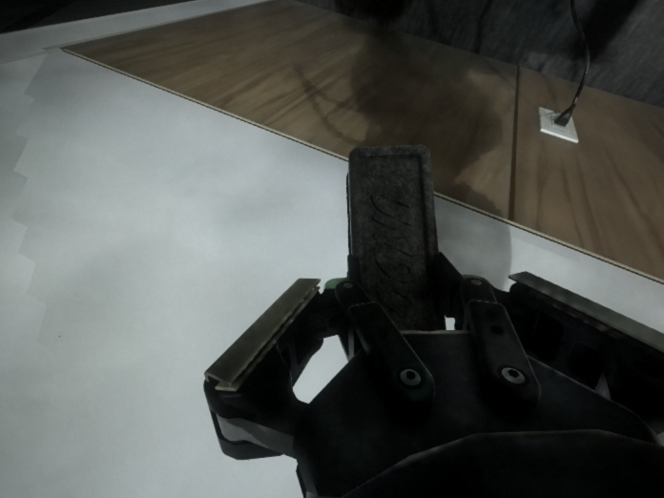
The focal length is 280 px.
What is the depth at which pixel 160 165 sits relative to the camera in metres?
0.389

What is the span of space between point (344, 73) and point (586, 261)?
25.21 inches

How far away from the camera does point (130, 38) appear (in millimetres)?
657

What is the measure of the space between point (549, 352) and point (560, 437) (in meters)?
0.095

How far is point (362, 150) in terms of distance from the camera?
17.2 centimetres

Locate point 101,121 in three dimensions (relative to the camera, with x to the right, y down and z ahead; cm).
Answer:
(-35.6, -19.7, 43.5)

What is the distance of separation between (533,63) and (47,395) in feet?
4.489

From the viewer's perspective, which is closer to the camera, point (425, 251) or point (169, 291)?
point (425, 251)

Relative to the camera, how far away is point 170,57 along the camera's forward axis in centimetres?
62.0

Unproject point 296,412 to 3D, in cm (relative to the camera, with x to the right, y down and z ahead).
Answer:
(-1.0, 4.5, 7.5)

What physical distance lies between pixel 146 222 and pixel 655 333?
15.62 inches

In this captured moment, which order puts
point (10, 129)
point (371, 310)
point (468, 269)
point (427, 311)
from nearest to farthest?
point (371, 310) → point (427, 311) → point (468, 269) → point (10, 129)

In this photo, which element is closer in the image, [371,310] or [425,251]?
[371,310]

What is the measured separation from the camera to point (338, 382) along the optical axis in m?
0.077

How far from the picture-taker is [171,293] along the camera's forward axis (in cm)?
27.3

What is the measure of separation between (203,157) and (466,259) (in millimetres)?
394

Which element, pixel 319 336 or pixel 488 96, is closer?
pixel 319 336

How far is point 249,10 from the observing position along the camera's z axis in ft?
3.069

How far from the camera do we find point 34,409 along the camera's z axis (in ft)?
0.666

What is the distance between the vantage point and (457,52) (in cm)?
95.6

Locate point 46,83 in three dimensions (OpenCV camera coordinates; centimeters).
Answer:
(-48.8, -28.3, 48.4)

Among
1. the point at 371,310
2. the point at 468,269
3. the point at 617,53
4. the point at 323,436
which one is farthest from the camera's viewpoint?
the point at 617,53

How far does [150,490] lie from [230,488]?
5.1 cm
